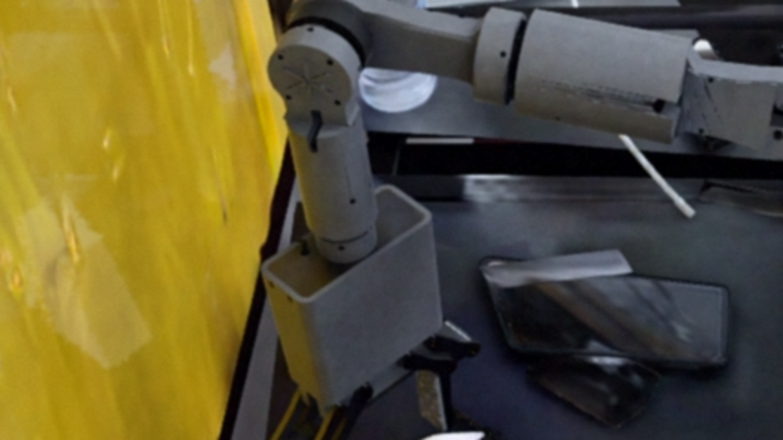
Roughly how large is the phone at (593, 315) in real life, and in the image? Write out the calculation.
Real span ~ 17.2 cm
Endpoints: (494, 307), (730, 326)
Span in the image = sqrt((730 - 494)**2 + (326 - 307)**2) = 237 px
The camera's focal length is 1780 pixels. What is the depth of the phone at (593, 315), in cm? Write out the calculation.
Depth = focal length * real span / span in the image = 1780 * 17.2 / 237 = 129.2 cm
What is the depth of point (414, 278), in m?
1.049
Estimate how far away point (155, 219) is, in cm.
110.1
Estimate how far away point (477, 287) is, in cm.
132.3
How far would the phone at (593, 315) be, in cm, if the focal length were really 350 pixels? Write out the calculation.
Depth = focal length * real span / span in the image = 350 * 17.2 / 237 = 25.4 cm
